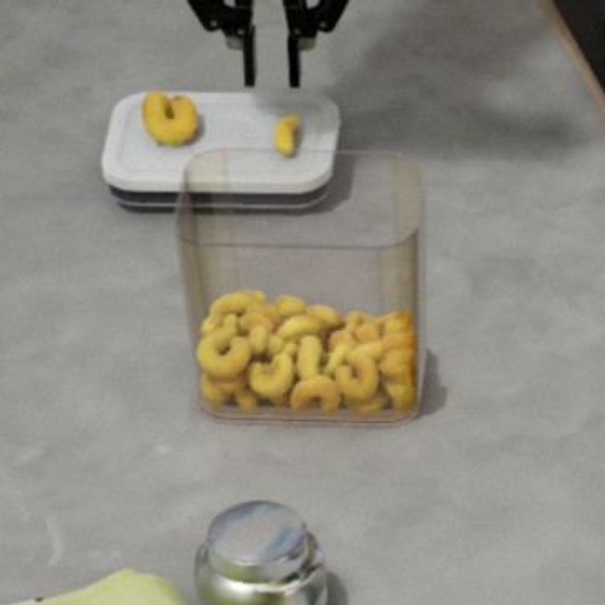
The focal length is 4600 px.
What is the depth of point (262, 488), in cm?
296.3
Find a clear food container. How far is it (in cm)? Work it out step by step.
Pixel: (344, 275)
Opposite edges: (299, 148), (299, 424)
Size in the image = 424 − 148 = 276 px
Real size ≈ 18.0 cm
Distance = focal length × real size ÷ size in the image = 4600 × 18.0 ÷ 276 = 300.0 cm
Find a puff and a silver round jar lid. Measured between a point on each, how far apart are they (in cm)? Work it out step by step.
Puff: at (185, 116), depth ≈ 319.2 cm
Silver round jar lid: at (237, 544), depth ≈ 283.0 cm
Offset across the image ≈ 29.7 cm
Depth offset = 319.2 − 283.0 = 36.2 cm
Straight-line distance = √(offset across the image² + depth offset²) = √(29.7² + 36.2²) = 46.8 cm
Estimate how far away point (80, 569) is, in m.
2.908
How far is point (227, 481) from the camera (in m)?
2.970
